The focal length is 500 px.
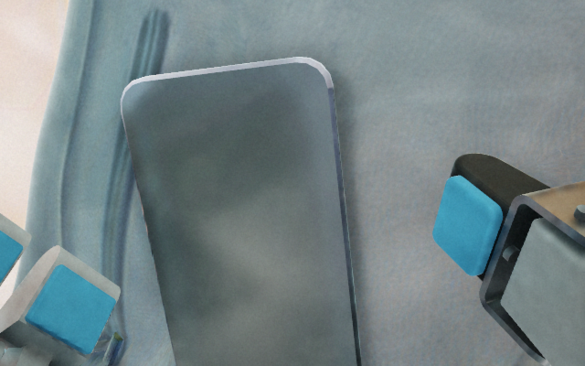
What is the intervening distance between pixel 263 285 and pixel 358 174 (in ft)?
0.179

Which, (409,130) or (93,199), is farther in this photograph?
(93,199)

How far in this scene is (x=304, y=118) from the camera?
168 millimetres

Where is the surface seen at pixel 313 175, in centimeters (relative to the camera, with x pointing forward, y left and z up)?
(17.3, -0.7, 0.3)

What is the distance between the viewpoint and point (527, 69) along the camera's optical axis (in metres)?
0.173

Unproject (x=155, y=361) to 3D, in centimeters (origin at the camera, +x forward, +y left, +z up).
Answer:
(22.4, 6.1, -8.0)

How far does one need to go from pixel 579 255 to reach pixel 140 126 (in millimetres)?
140

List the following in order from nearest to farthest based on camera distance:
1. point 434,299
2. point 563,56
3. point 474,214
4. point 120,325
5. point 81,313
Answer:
point 474,214 < point 81,313 < point 563,56 < point 434,299 < point 120,325

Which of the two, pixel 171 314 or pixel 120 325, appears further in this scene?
pixel 120 325

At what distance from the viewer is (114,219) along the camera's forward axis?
0.210 metres

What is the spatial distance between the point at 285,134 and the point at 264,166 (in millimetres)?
14

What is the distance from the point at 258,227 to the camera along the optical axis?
0.181m

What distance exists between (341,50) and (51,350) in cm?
13.3

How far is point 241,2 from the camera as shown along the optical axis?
183mm

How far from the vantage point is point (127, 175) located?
0.201m

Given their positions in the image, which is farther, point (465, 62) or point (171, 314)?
point (171, 314)

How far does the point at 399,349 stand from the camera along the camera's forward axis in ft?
0.672

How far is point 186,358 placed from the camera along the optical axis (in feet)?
0.664

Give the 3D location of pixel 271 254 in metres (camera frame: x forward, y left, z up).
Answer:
(0.184, 0.008, -0.026)

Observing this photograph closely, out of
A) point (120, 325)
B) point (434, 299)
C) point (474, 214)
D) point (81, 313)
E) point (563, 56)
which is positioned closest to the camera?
point (474, 214)

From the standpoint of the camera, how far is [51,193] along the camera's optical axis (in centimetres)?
23.4

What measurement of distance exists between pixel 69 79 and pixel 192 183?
0.290ft

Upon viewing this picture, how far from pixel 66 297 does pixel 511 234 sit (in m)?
0.123
